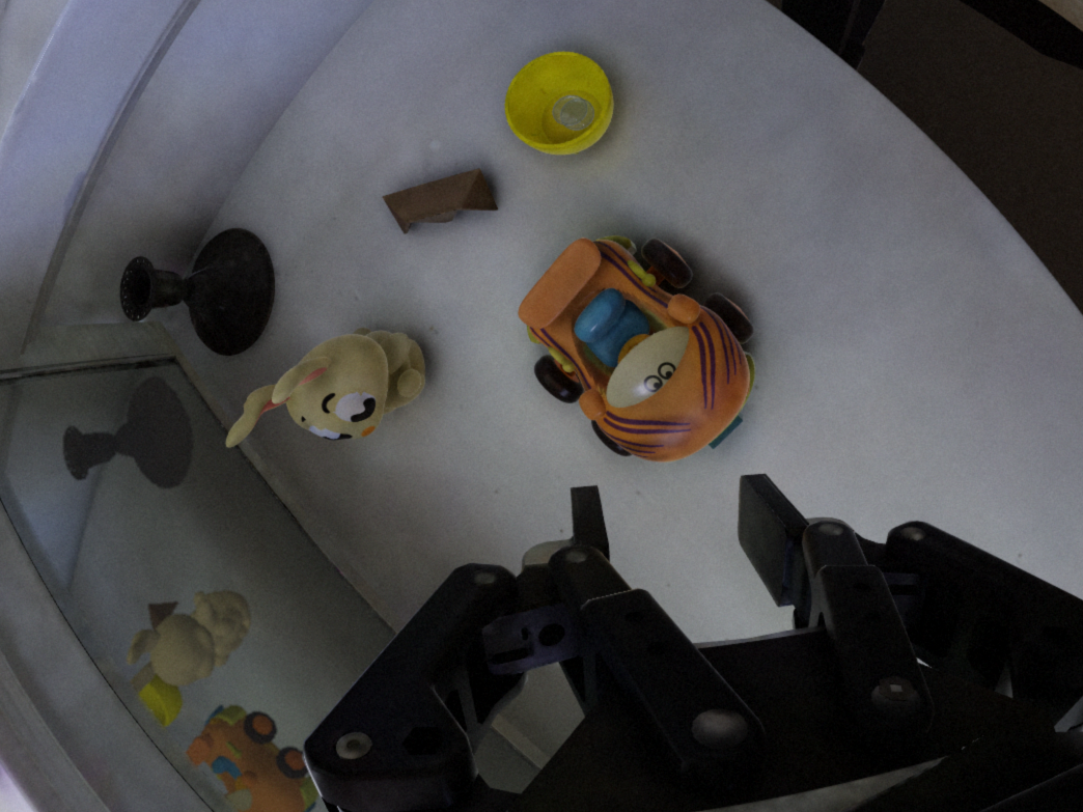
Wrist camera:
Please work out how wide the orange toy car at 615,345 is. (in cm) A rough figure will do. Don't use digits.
seven centimetres
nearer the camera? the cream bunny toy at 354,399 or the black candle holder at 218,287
the cream bunny toy
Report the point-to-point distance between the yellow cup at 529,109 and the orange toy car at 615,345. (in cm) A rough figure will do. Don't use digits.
fifteen centimetres
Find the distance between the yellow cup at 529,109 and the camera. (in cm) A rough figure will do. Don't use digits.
thirty-two centimetres
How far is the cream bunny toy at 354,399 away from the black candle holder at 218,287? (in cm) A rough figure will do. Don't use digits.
nineteen centimetres
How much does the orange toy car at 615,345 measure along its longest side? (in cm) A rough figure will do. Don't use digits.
twelve centimetres
